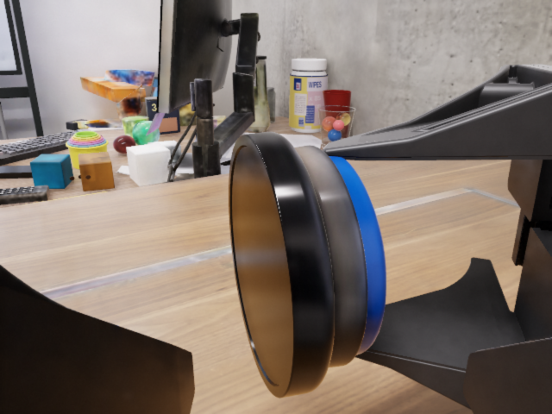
to point at the blue button at (312, 267) how must the gripper move in left right and up down
Answer: left 0.3cm and up 1.8cm
Do you know how far the fingertips are from the spot at (384, 359)?
A) 4.5cm
B) 11.0cm
C) 7.1cm
Answer: C
How far do the fingertips need to slide left or right to match up with the spot at (426, 266)?
A) right 14.0cm
B) left 14.0cm
Answer: A
The gripper tips — how far from the spot at (257, 316)?
A) 8.8cm
B) 4.1cm
C) 6.0cm
Answer: C
